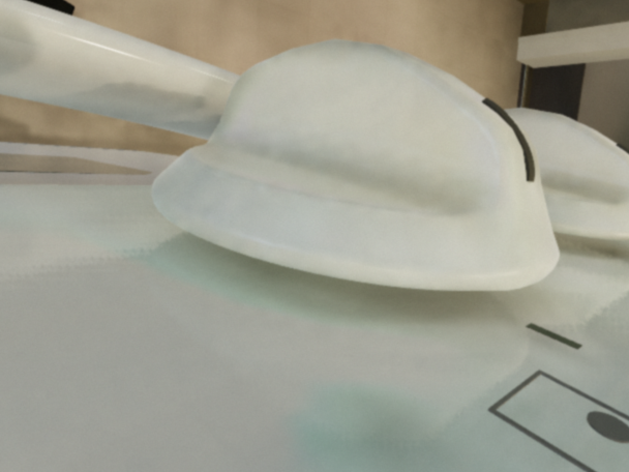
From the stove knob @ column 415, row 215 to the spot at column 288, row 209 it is 14 millimetres.
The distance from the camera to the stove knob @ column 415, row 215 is 51 millimetres.
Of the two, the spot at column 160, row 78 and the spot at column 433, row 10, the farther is the spot at column 433, row 10.
